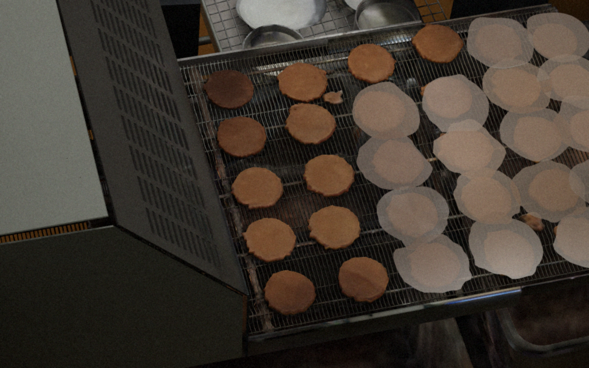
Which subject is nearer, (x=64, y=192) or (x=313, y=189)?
(x=64, y=192)

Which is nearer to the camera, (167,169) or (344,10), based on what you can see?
(167,169)

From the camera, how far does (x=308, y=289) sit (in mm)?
3481

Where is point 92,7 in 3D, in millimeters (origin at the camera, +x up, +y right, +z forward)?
(294, -336, 3305)

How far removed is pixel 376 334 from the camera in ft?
12.658

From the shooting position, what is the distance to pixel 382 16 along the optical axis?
13.571 feet

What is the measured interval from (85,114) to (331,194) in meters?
0.480

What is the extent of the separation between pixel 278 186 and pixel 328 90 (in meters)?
0.460

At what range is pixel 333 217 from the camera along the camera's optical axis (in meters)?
3.570

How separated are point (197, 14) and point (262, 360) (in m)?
0.684

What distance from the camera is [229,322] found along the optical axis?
3.302 meters

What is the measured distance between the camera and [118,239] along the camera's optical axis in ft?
9.884

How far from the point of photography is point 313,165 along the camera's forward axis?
3.632 meters

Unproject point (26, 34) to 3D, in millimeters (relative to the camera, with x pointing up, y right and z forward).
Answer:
(237, -425, 3145)

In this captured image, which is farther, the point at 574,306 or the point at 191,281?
the point at 574,306

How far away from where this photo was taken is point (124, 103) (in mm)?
3222

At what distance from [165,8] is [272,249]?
59.5 cm
